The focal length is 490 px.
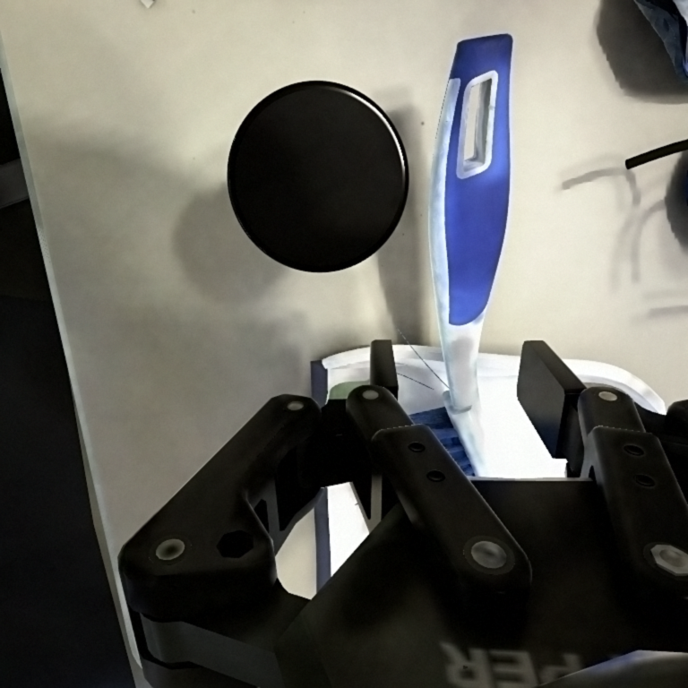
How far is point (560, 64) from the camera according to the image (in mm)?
226

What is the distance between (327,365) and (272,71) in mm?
135

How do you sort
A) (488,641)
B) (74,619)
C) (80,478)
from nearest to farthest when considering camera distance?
1. (488,641)
2. (80,478)
3. (74,619)

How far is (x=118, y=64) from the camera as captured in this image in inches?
8.15

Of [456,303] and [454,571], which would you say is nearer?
[454,571]

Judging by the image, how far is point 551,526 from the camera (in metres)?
0.084

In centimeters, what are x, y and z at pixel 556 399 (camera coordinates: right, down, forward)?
(5.8, 1.5, 13.5)

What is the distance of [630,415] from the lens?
0.112 m

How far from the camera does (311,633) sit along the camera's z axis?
0.066 metres

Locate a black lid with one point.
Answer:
(327, 206)

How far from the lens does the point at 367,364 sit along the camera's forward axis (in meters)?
0.255

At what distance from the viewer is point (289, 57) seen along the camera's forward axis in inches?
8.40

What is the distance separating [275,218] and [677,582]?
0.115m

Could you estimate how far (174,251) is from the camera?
23.3 centimetres

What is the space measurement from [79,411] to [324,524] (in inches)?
5.70

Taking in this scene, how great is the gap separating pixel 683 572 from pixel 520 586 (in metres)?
0.023

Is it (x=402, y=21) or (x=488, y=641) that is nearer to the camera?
(x=488, y=641)

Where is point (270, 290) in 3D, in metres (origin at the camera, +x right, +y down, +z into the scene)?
(-0.036, -0.026, 0.244)
